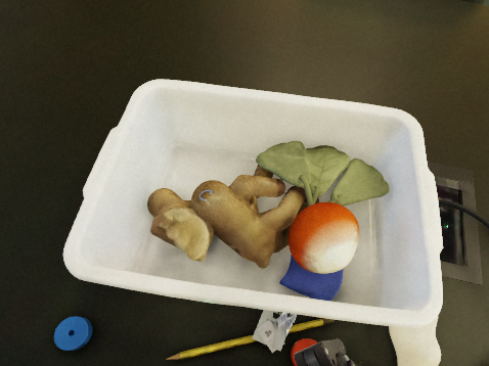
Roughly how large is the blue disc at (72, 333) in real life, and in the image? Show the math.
True size ~ 3.8 cm
Endpoints: (54, 333), (91, 333)
Apparent size = 91 - 54 = 37 px
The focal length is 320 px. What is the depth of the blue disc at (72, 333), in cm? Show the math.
Distance = focal length * true size / apparent size = 320 * 3.8 / 37 = 32.9 cm
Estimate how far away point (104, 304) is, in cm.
37.8
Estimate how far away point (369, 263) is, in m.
0.41
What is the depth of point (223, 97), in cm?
40.7
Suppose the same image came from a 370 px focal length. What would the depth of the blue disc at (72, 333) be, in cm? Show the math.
Distance = focal length * true size / apparent size = 370 * 3.8 / 37 = 38.0 cm
